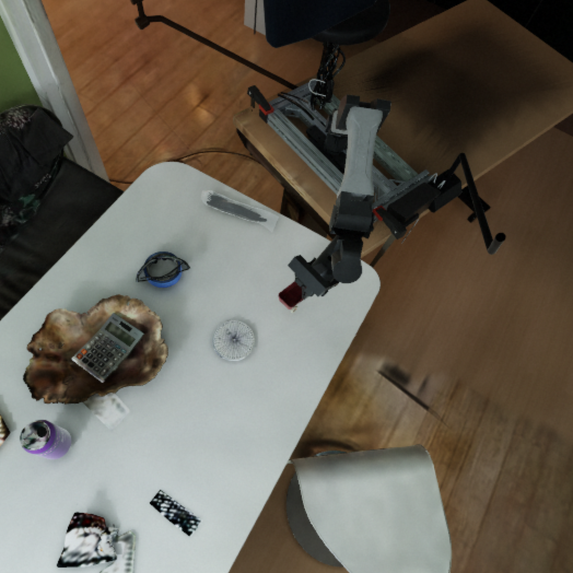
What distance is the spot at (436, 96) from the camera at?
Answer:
1554 mm.
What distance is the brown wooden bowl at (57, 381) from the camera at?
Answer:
953 mm.
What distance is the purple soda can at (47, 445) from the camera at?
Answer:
830 mm.
